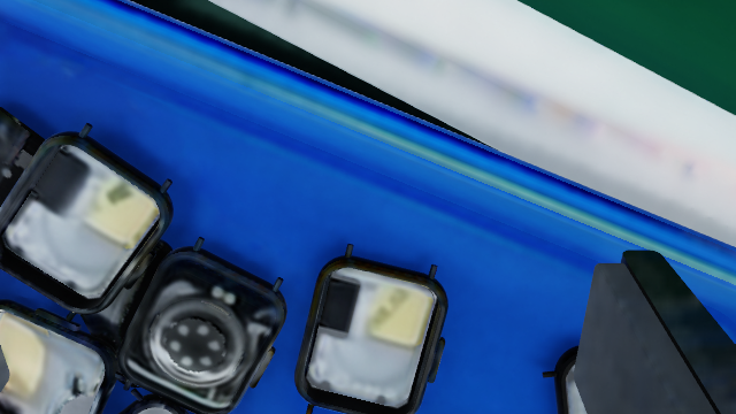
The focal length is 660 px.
* **fingertip line-up move for the shut housing at column 215, row 323:** 29 mm left, then 57 mm down
* **gripper-frame vertical shift to the black housing at column 397, row 343:** 70 mm down
* **the black housing at column 397, row 343 z distance from camera:** 179 mm
* **distance, fingertips to the open housing at column 94, row 228:** 110 mm
* **TCP to the shut housing at column 215, row 323 along tool axis:** 70 mm
* **jaw tip to point column 194, row 332 distance:** 98 mm
* **tool-frame planar fingertip move to point column 360, row 323:** 7 mm right, then 65 mm down
* **point column 260, row 336 forward offset from the jaw tips along the gripper's pointing direction:** 71 mm
